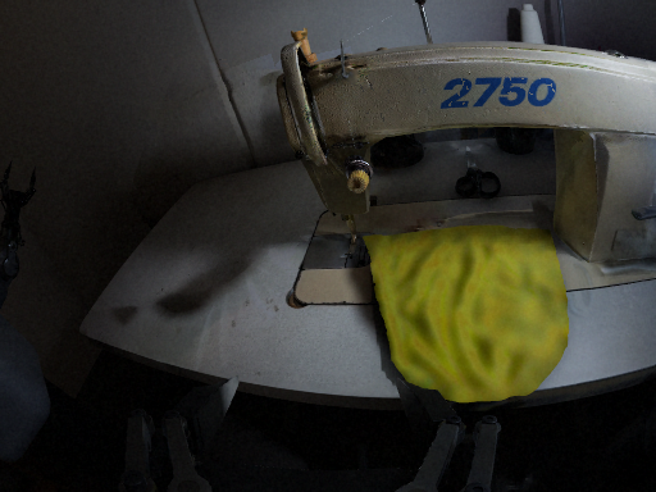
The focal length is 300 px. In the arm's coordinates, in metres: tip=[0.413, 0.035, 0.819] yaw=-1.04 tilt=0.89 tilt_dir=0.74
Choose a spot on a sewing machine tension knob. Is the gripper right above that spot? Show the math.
Sewing machine tension knob: at (358, 177)
Where the gripper would land: (398, 482)
Gap right in the picture ≈ 0.043 m (measured parallel to the ground, though from here the point appears left of the landing spot)
Gap up in the picture ≈ 0.146 m
Picture right, in the arm's axes = (cos(yaw), sin(yaw)) = (cos(-1.04), sin(-1.04)) = (0.506, -0.862)
Picture up, in the arm's axes = (-sin(yaw), cos(yaw)) = (0.862, 0.506)
Move = gap right × picture right + gap up × picture up = 0.043 × (0.506, -0.862) + 0.146 × (0.862, 0.506) = (0.148, 0.037) m
Target = tip + move = (0.413, 0.035) + (0.148, 0.037) = (0.561, 0.072) m
Distance to move = √(0.148² + 0.037²) = 0.153 m
Lined up (within 0.02 m)? 0.153 ≥ 0.02, so no
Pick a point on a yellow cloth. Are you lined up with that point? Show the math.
Yellow cloth: at (499, 297)
Where the gripper would land: (398, 482)
Gap right in the picture ≈ 0.159 m
Gap up in the picture ≈ 0.095 m
Picture right, in the arm's axes = (cos(yaw), sin(yaw)) = (cos(-1.04), sin(-1.04)) = (0.506, -0.862)
Picture up, in the arm's axes = (-sin(yaw), cos(yaw)) = (0.862, 0.506)
Move = gap right × picture right + gap up × picture up = 0.159 × (0.506, -0.862) + 0.095 × (0.862, 0.506) = (0.162, -0.089) m
Target = tip + move = (0.413, 0.035) + (0.162, -0.089) = (0.575, -0.054) m
Distance to move = √(0.162² + (-0.089)²) = 0.185 m
Lined up (within 0.02 m)? 0.185 ≥ 0.02, so no
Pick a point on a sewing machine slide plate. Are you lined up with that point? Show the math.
Sewing machine slide plate: at (335, 259)
Where the gripper would land: (398, 482)
Gap right in the picture ≈ -0.009 m
Gap up in the picture ≈ 0.205 m
Picture right, in the arm's axes = (cos(yaw), sin(yaw)) = (cos(-1.04), sin(-1.04)) = (0.506, -0.862)
Picture up, in the arm's axes = (-sin(yaw), cos(yaw)) = (0.862, 0.506)
Move = gap right × picture right + gap up × picture up = -0.009 × (0.506, -0.862) + 0.205 × (0.862, 0.506) = (0.172, 0.111) m
Target = tip + move = (0.413, 0.035) + (0.172, 0.111) = (0.585, 0.146) m
Distance to move = √(0.172² + 0.111²) = 0.205 m
Lined up (within 0.02 m)? 0.205 ≥ 0.02, so no
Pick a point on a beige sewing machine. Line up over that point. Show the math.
Beige sewing machine: at (605, 231)
Where the gripper would land: (398, 482)
Gap right in the picture ≈ 0.303 m
Gap up in the picture ≈ 0.110 m
Picture right, in the arm's axes = (cos(yaw), sin(yaw)) = (cos(-1.04), sin(-1.04)) = (0.506, -0.862)
Picture up, in the arm's axes = (-sin(yaw), cos(yaw)) = (0.862, 0.506)
Move = gap right × picture right + gap up × picture up = 0.303 × (0.506, -0.862) + 0.110 × (0.862, 0.506) = (0.248, -0.206) m
Target = tip + move = (0.413, 0.035) + (0.248, -0.206) = (0.661, -0.171) m
Distance to move = √(0.248² + (-0.206)²) = 0.322 m
Lined up before the move (within 0.02 m)? 0.322 ≥ 0.02, so no
